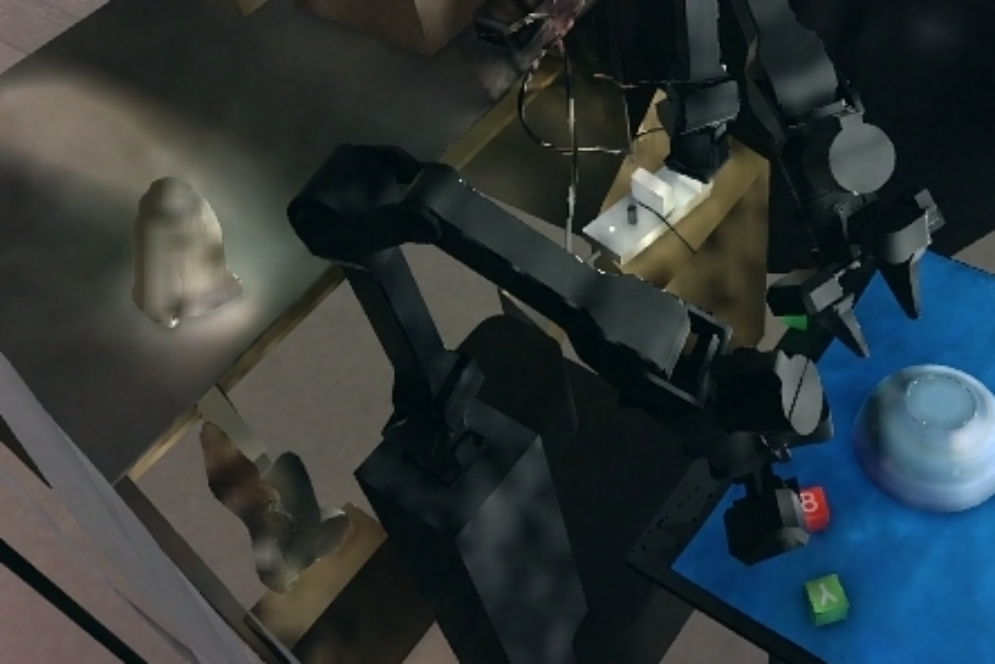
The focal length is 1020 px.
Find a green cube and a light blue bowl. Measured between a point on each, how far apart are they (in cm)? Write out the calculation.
Green cube: pixel (823, 602), depth ≈ 87.7 cm
Light blue bowl: pixel (922, 422), depth ≈ 92.8 cm
Difference in the image plane ≈ 17.9 cm
Depth difference = 92.8 - 87.7 = 5.1 cm
Straight-line distance = sqrt(difference in the image plane^2 + depth difference^2) = sqrt(17.9^2 + 5.1^2) = 18.6 cm
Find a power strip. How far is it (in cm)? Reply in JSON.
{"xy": [615, 234], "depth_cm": 158.3}
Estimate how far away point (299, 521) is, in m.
1.34
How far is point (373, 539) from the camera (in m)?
1.49
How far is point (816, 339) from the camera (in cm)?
109.4
